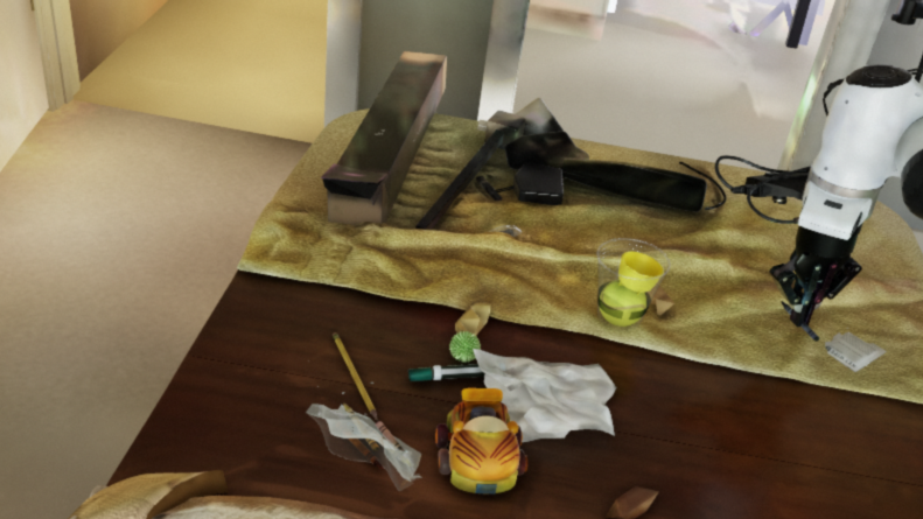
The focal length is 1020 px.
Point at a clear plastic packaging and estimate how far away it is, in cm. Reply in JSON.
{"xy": [385, 450], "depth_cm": 110.2}
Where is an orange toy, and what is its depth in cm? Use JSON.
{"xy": [473, 423], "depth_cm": 113.3}
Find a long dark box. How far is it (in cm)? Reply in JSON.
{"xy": [398, 123], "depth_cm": 165.2}
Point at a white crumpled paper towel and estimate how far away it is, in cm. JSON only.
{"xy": [575, 392], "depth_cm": 128.0}
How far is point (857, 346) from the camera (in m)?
1.426
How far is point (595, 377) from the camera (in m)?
1.304
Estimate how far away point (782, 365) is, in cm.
137.6
